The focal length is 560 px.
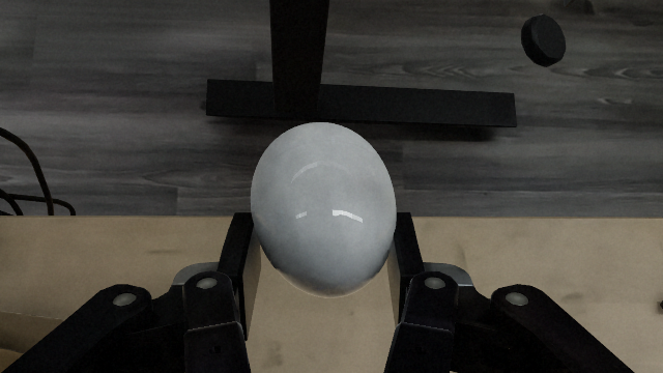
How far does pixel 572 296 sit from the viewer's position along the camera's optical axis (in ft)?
0.93

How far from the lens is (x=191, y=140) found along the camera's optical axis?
1238 mm

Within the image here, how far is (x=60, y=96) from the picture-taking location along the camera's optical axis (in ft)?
4.05

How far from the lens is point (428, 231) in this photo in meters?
0.28

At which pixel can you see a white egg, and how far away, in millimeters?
(307, 224), 149 millimeters

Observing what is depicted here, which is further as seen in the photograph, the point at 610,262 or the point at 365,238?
the point at 610,262

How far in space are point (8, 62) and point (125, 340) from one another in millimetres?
1334

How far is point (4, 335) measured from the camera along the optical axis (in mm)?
226

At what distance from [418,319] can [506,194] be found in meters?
1.22

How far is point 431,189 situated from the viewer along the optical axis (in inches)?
49.76

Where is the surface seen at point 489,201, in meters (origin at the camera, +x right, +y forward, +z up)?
(0.359, 1.270, -0.034)

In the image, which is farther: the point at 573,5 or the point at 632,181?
the point at 573,5

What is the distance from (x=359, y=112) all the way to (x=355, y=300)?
947 mm

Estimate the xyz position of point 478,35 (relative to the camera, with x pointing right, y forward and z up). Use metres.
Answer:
(0.357, 1.362, 0.367)

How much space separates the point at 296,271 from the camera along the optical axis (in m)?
0.15

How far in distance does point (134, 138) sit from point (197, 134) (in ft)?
0.45

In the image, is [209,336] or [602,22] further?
[602,22]

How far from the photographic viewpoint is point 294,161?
0.16 metres
